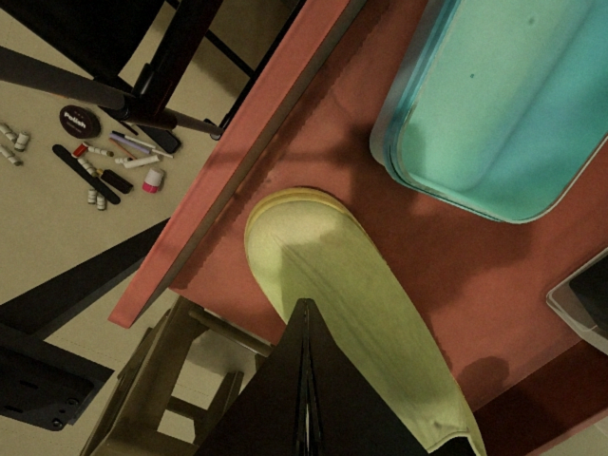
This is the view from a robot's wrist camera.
more remote of pixel <493, 160> and the round dark shoe polish tin at <70, 114>	the round dark shoe polish tin at <70, 114>
depth reading for pixel <141, 441>	31.7 cm
distance between the round dark shoe polish tin at <70, 114> and pixel <196, 120>	47.7 cm
depth reading for pixel <196, 120>	24.3 cm
the black nail file at <85, 173> camera range	52.6 cm
depth of pixel <248, 207>	17.0 cm
distance to pixel <96, 244> minus distance to pixel <497, 179>	43.8 cm
pixel <485, 199> camera range	15.5 cm
